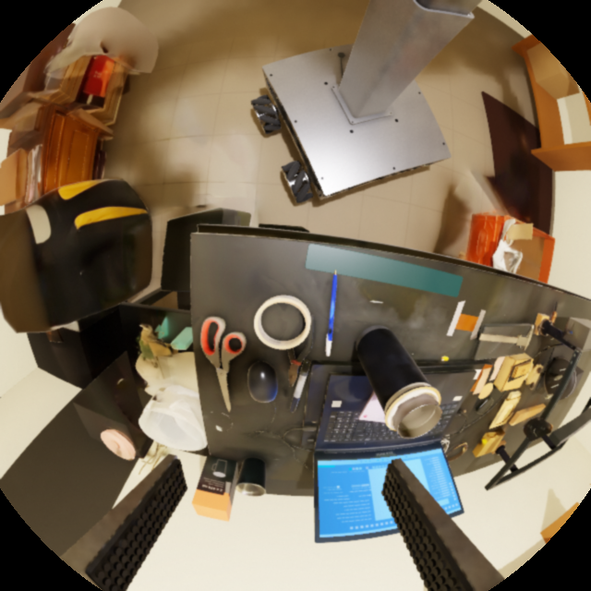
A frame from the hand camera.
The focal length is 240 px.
How much farther into the scene does the black bag at x=107, y=249 lie than the white plastic bag at x=180, y=425 in m? Use a full sentence.
Seen from the camera, the black bag at x=107, y=249 lies further off than the white plastic bag at x=180, y=425 by about 0.202 m.
How far would I have to move to get from the spot at x=319, y=425 to the black tumbler at x=388, y=361 in a straight line in m? Use a full sentence.
The distance separating the spot at x=319, y=425 and the black tumbler at x=388, y=361 is roughly 0.250 m.
Could you estimate how far the black tumbler at x=388, y=361 is from the camera in m? Use a full sentence.
From the viewpoint of this photo, the black tumbler at x=388, y=361 is 0.321 m away.
Compare the depth of the blue pen at x=334, y=286 and the spot at x=398, y=160. Which is farther? Use a full sentence.
Of the blue pen at x=334, y=286 and the spot at x=398, y=160, the camera is farther from the spot at x=398, y=160.
Distance from camera to the spot at x=405, y=454: does it exceed 0.7 m?
nope
between the spot at x=319, y=425 and the spot at x=134, y=91 which is further from camera
Use a full sentence.
Given the spot at x=319, y=425 and the spot at x=134, y=91, the farther one from the lens is the spot at x=134, y=91.
State how much farther from the camera the spot at x=128, y=120 is than the spot at x=324, y=67. (Unit: m) Use a full sentence.
The spot at x=128, y=120 is more remote from the camera than the spot at x=324, y=67 by 0.289 m.
